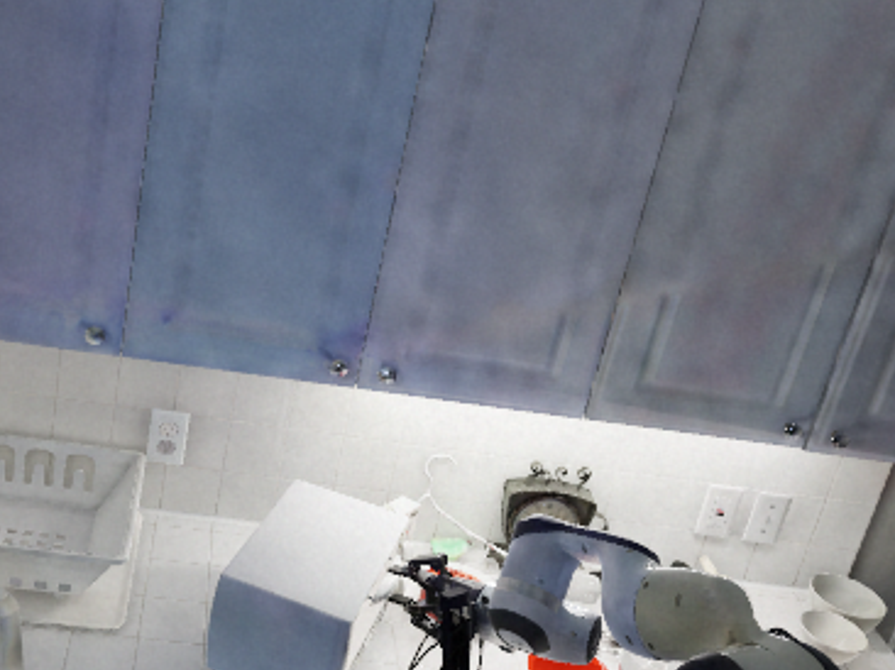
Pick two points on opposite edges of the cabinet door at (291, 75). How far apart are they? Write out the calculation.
Physical size ≈ 37.2 cm
Endpoints: (159, 57), (415, 92)
Size in pixels = sqrt((415 - 159)^2 + (92 - 57)^2) = 258 px
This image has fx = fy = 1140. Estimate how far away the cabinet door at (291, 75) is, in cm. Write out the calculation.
Distance = focal length * physical size / size in pixels = 1140 * 37.2 / 258 = 164.4 cm
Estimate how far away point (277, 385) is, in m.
2.17
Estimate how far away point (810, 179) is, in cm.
173.4
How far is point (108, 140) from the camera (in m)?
1.66
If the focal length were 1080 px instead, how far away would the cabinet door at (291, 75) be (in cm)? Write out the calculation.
Distance = focal length * physical size / size in pixels = 1080 * 37.2 / 258 = 155.7 cm
